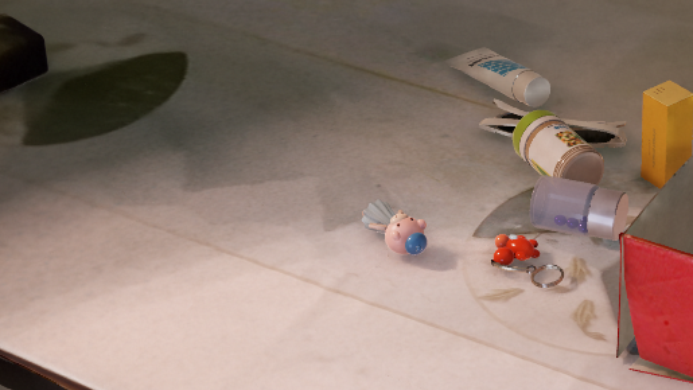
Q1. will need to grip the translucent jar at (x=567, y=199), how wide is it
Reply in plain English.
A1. My estimate is 5 cm.

